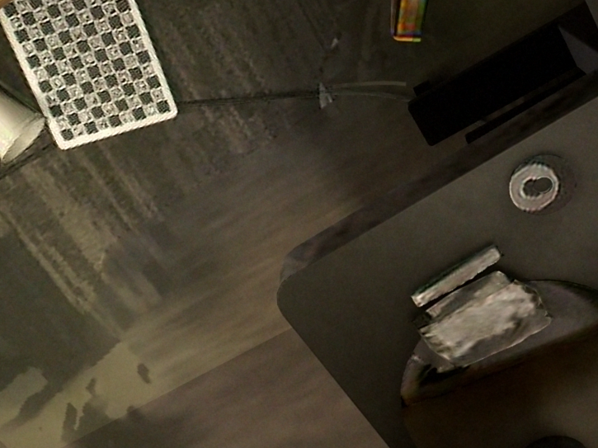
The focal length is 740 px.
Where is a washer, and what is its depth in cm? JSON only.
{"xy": [532, 205], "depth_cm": 28.5}
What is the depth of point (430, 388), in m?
0.317
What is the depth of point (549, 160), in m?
0.278
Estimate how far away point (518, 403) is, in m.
0.320
